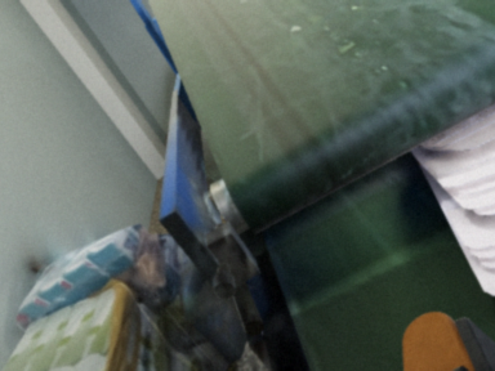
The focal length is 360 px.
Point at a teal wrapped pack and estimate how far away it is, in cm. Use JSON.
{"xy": [88, 264], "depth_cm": 96.6}
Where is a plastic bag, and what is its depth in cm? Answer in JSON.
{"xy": [164, 276], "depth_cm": 102.7}
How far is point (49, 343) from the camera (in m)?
0.894
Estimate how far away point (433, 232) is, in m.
0.235
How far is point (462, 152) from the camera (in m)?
0.244
